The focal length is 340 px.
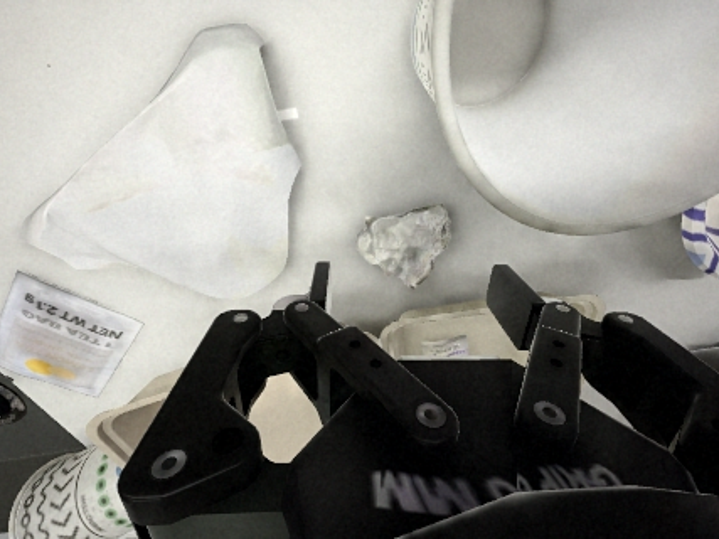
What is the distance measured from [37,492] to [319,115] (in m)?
0.36

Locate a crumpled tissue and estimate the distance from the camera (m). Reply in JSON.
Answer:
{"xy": [408, 258], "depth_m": 0.201}

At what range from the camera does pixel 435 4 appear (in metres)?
0.06

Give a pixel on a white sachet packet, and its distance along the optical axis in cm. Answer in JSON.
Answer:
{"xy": [37, 332], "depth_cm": 24.7}

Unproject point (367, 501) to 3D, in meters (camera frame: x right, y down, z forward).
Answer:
(0.002, 0.041, 0.061)

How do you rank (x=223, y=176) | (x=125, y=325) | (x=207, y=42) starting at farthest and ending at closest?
1. (x=125, y=325)
2. (x=223, y=176)
3. (x=207, y=42)

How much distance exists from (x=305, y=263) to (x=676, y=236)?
0.800 ft

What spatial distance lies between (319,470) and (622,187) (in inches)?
4.08

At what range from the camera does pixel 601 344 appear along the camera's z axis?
4.39 inches

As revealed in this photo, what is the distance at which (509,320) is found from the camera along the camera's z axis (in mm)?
142

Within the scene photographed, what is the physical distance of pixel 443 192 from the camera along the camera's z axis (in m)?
0.20

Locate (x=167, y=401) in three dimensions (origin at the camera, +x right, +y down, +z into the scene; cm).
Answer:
(-4.2, 2.9, 7.7)

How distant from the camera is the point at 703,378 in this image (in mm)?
87

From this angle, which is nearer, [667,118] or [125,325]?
[667,118]

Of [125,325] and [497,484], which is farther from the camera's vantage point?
[125,325]

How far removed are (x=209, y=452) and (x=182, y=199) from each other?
0.473ft

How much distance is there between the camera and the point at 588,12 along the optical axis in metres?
0.13

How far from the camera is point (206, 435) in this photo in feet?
0.23

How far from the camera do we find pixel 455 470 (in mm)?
66
